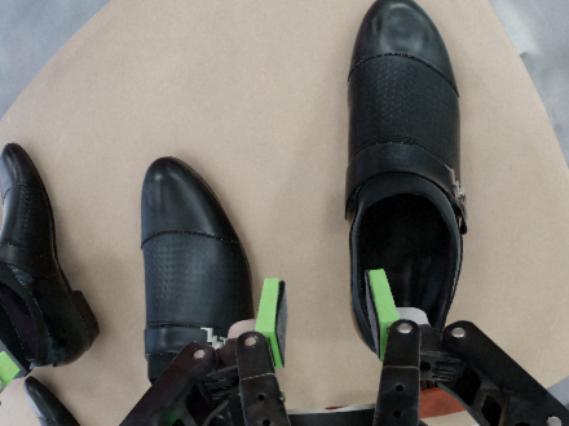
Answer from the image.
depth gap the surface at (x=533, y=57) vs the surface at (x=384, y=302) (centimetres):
79.3
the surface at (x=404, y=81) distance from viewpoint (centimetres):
21.0
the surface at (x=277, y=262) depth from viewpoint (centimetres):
30.3
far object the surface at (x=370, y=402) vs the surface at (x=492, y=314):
surface at (x=370, y=402)
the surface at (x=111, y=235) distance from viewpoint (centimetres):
34.2
